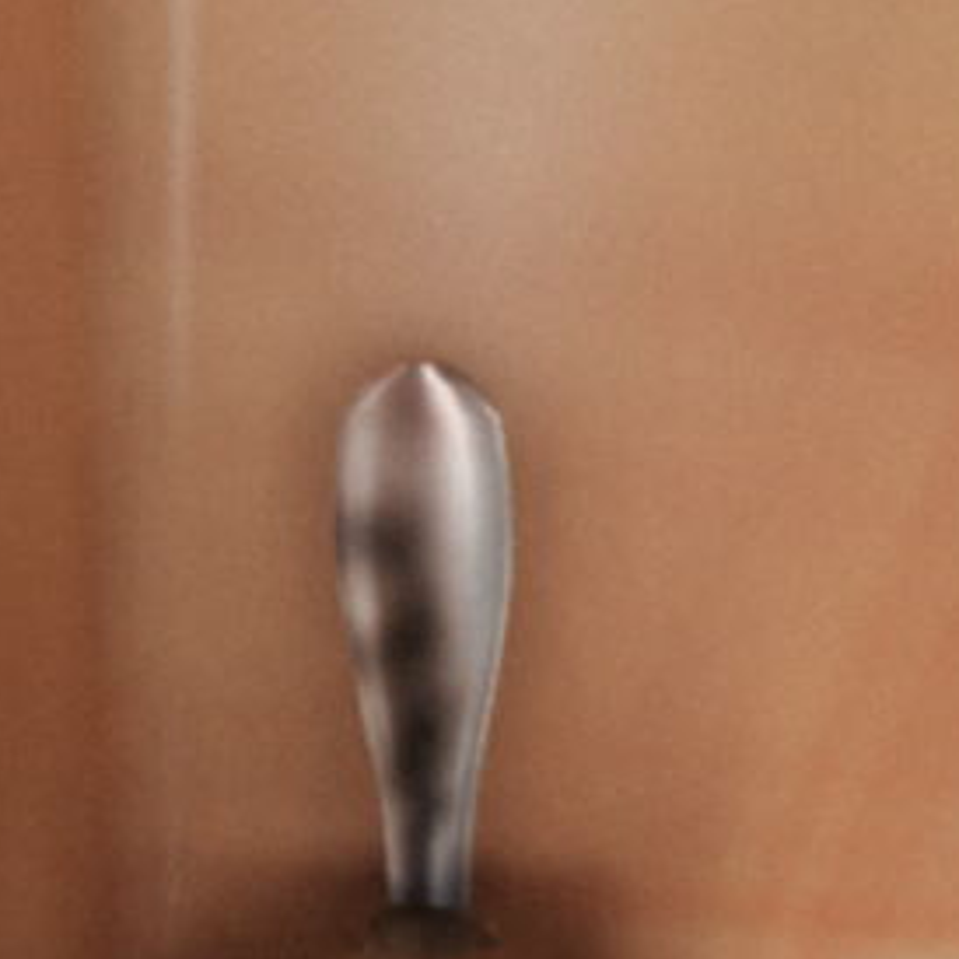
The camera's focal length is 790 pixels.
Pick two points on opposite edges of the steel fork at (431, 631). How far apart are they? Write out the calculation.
True size ≈ 1.6 cm
Edge pixels: (347, 631), (503, 631)
Size in pixels = 503 - 347 = 156 px
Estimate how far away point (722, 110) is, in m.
0.068
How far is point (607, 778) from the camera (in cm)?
9.7
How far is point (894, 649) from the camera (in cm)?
8.9
